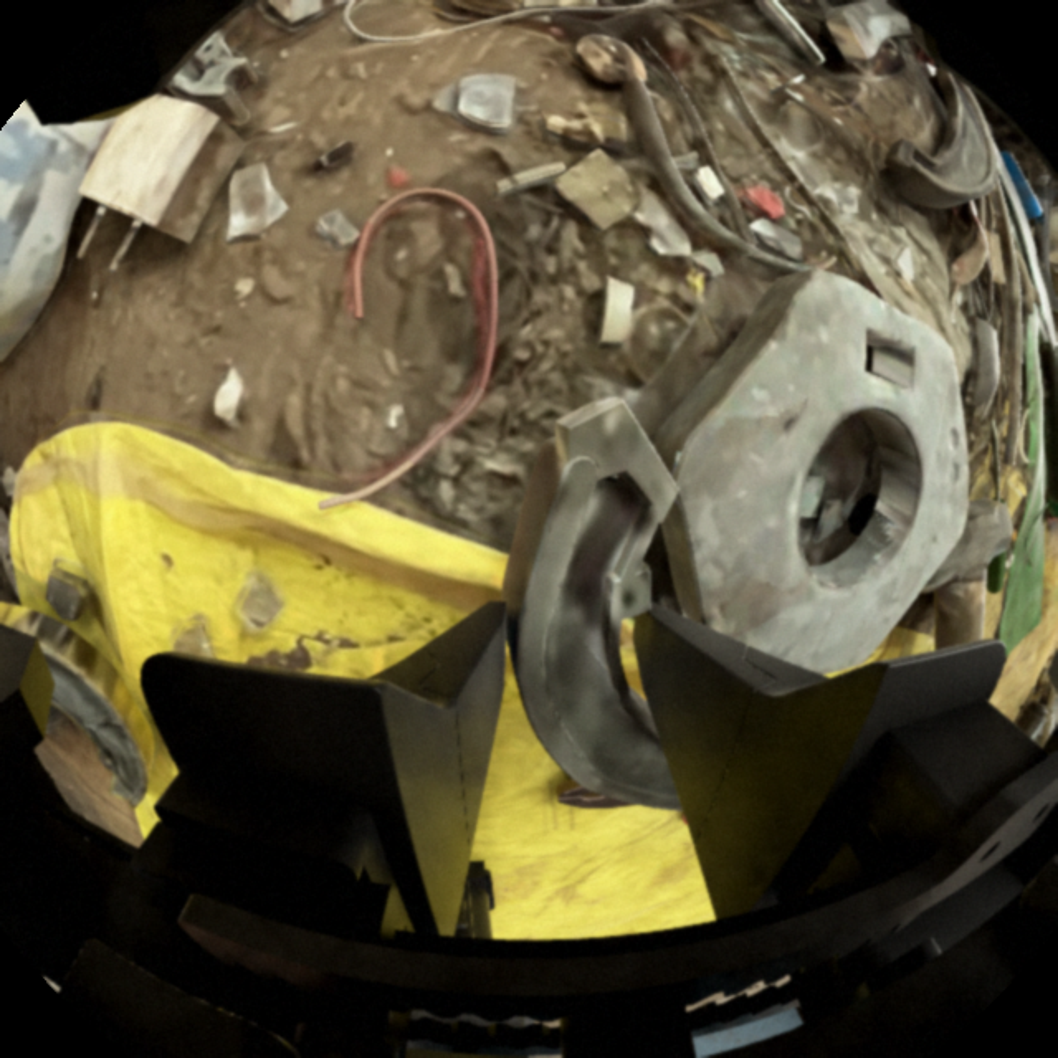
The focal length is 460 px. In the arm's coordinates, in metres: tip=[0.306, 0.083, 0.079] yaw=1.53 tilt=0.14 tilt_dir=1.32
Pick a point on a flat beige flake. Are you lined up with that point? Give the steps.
Flat beige flake: pixel (594, 190)
Where the gripper would land: (522, 530)
Error right in the picture: about 0.025 m
Error up in the picture: about 0.134 m
Picture right, in the arm's axes = (cos(yaw), sin(yaw)) = (cos(1.53), sin(1.53)) = (0.041, 0.999)
Picture up, in the arm's axes = (-sin(yaw), cos(yaw)) = (-0.999, 0.041)
Move = error right * picture right + error up * picture up = 0.025 * (0.041, 0.999) + 0.134 * (-0.999, 0.041) = (-0.133, 0.030) m
Target = tip + move = (0.306, 0.083) + (-0.133, 0.030) = (0.173, 0.113) m
Distance to move = sqrt((-0.133)^2 + 0.030^2) = 0.136 m
Lined up (within 0.02 m)? 0.136 >= 0.02, so no
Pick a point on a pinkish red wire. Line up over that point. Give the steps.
Pinkish red wire: pixel (430, 190)
Where the gripper would land: (522, 530)
Error right in the picture: about -0.036 m
Error up in the picture: about 0.130 m
Picture right, in the arm's axes = (cos(yaw), sin(yaw)) = (cos(1.53), sin(1.53)) = (0.041, 0.999)
Picture up, in the arm's axes = (-sin(yaw), cos(yaw)) = (-0.999, 0.041)
Move = error right * picture right + error up * picture up = -0.036 * (0.041, 0.999) + 0.130 * (-0.999, 0.041) = (-0.131, -0.031) m
Target = tip + move = (0.306, 0.083) + (-0.131, -0.031) = (0.175, 0.052) m
Distance to move = sqrt((-0.131)^2 + (-0.031)^2) = 0.135 m
Lined up to begin with (within 0.02 m)? 0.135 >= 0.02, so no
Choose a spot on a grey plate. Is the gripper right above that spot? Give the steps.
Grey plate: pixel (741, 541)
Where the gripper would land: (522, 530)
Error right in the picture: about 0.069 m
Error up in the picture: about 0.009 m (as if seen from straight overhead; perspective puts the point's pixel below the landing spot)
Picture right, in the arm's axes = (cos(yaw), sin(yaw)) = (cos(1.53), sin(1.53)) = (0.041, 0.999)
Picture up, in the arm's axes = (-sin(yaw), cos(yaw)) = (-0.999, 0.041)
Move = error right * picture right + error up * picture up = 0.069 * (0.041, 0.999) + 0.009 * (-0.999, 0.041) = (-0.006, 0.069) m
Target = tip + move = (0.306, 0.083) + (-0.006, 0.069) = (0.300, 0.152) m
Distance to move = sqrt((-0.006)^2 + 0.069^2) = 0.069 m
Lined up (within 0.02 m)? 0.069 >= 0.02, so no
